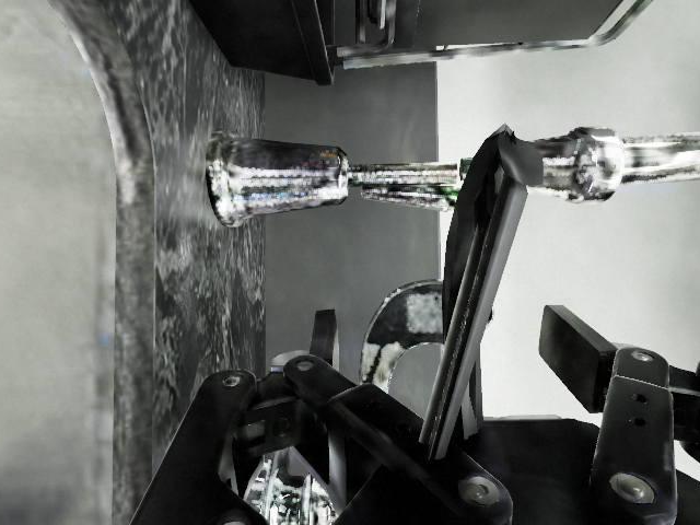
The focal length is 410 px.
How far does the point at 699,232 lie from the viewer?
0.795 ft

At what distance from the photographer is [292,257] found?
9.53 inches

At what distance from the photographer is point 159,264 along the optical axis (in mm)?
124

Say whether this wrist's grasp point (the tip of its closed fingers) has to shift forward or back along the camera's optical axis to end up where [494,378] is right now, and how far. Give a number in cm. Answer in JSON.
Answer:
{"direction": "forward", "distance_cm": 7.6}

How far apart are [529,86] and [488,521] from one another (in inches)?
10.10

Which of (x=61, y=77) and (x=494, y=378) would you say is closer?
(x=61, y=77)

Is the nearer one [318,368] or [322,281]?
[318,368]

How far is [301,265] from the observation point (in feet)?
0.792

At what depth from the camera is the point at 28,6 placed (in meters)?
0.103

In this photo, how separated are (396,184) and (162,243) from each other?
94mm

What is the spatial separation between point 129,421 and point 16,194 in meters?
0.079

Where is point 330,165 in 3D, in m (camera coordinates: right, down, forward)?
(-0.008, -0.039, 0.164)

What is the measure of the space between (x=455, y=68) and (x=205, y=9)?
6.41 inches

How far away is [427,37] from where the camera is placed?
0.551ft

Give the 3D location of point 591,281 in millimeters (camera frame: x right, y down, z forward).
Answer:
(145, 11, 245)

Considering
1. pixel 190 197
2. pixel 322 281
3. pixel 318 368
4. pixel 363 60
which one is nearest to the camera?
pixel 318 368

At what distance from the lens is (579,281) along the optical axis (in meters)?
0.245

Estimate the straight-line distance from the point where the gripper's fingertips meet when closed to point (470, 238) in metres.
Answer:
0.096

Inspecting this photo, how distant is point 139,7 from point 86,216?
63 millimetres

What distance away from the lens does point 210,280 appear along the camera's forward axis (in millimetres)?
163

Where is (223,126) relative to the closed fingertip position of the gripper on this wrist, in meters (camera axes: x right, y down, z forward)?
(-0.089, -0.083, 0.009)

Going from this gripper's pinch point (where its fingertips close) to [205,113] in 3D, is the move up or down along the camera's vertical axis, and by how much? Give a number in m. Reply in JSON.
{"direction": "up", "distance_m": 0.081}

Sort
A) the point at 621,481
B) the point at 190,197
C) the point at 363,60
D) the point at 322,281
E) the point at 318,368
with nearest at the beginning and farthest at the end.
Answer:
1. the point at 621,481
2. the point at 318,368
3. the point at 190,197
4. the point at 363,60
5. the point at 322,281

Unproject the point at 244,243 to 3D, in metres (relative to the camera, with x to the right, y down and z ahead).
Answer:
(-0.053, -0.010, 0.205)

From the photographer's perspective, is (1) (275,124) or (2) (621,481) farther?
(1) (275,124)

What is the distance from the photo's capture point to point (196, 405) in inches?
3.84

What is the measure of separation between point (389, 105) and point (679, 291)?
20.4 cm
